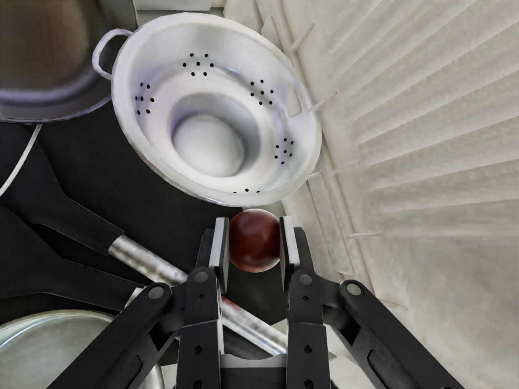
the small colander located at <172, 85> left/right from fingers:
Left 4.6 cm.
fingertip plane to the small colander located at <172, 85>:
3.9 cm.
